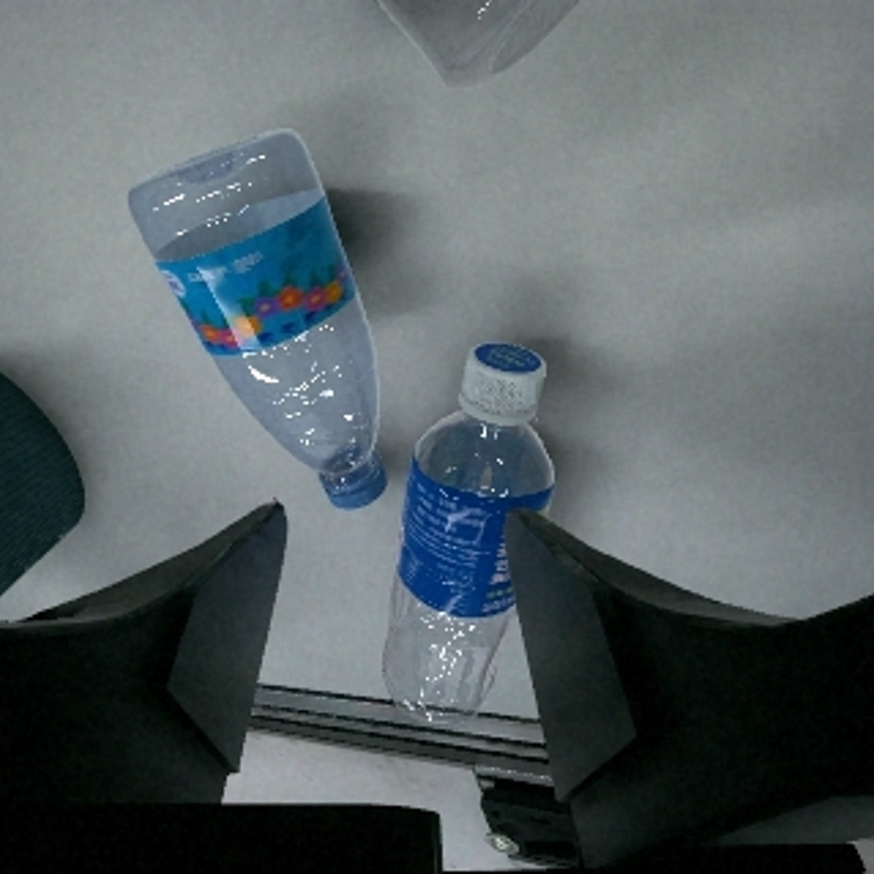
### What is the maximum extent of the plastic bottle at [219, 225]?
14.9 cm.

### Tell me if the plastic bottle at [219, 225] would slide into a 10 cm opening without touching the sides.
Yes.

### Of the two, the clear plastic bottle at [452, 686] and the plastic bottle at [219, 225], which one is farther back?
The clear plastic bottle.

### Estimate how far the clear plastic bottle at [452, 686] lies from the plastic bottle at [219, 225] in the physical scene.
23.2 cm.

